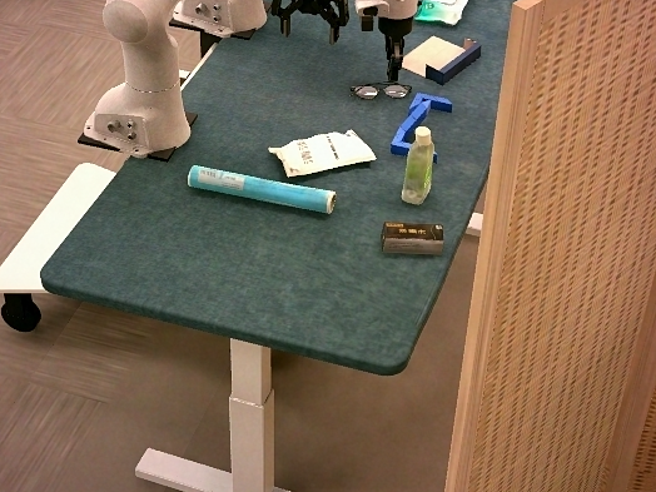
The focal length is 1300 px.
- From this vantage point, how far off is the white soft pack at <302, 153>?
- Maybe 2.68m.
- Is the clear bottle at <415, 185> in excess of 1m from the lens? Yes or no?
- Yes
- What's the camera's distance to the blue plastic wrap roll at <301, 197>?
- Around 2.56m.
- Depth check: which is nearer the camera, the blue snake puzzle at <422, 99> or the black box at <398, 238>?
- the black box
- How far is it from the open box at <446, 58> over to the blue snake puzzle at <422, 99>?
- approx 0.21m
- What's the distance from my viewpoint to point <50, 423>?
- Looks like 3.12m.
